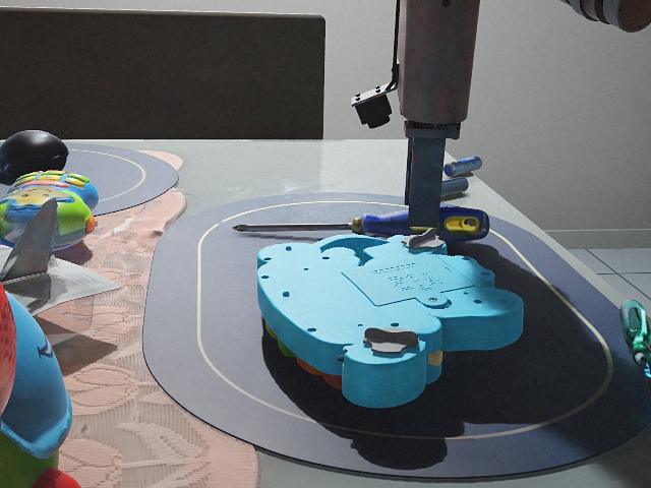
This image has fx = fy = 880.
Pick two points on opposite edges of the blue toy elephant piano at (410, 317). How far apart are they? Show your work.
Real span ~ 13.7 cm
Edge pixels: (266, 328), (523, 309)
Span in pixels = sqrt((523 - 266)**2 + (328 - 309)**2) = 258 px
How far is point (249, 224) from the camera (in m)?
0.714
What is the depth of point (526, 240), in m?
0.700
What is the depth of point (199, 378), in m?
0.462
